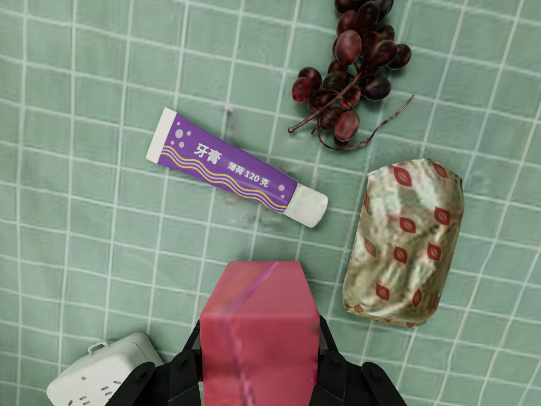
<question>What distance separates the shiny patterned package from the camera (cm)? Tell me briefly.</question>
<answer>The shiny patterned package sits about 14.4 cm away.</answer>
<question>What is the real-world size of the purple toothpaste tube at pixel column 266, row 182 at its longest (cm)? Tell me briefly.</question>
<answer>Somewhere around 14.0 cm.</answer>
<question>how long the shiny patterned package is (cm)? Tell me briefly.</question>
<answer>Somewhere around 16.2 cm.</answer>
